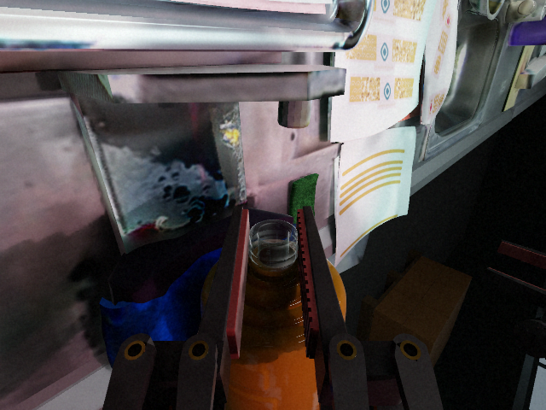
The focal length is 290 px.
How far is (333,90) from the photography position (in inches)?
4.14

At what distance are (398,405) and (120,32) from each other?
166mm

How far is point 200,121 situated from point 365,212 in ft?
1.025

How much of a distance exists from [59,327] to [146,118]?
5.88 inches

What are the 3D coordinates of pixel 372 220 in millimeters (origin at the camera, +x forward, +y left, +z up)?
(457, -158, -25)

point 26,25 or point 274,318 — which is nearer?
point 26,25

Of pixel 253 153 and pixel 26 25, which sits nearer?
pixel 26 25

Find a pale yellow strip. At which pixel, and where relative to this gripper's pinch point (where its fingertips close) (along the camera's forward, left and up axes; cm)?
(522, 65), offset (87.4, -89.6, 51.3)

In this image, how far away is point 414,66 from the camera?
0.405 m

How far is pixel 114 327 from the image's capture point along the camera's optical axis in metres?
0.162

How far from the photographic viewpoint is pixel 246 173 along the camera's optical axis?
26.5 cm

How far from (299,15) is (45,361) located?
0.283 meters

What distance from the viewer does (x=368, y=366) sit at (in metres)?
0.089

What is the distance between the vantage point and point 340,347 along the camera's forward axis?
0.090 metres

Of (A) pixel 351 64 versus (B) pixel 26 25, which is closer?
(B) pixel 26 25

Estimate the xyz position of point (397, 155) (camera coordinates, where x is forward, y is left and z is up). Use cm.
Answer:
(47.8, -20.6, 8.2)

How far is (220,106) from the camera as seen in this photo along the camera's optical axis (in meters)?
0.206

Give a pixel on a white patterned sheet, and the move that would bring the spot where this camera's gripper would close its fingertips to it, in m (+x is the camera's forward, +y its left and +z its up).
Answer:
(436,73), offset (0.309, -0.266, 0.226)

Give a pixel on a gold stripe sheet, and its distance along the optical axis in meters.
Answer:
(386, 193), 0.478 meters

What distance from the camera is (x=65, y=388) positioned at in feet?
0.677
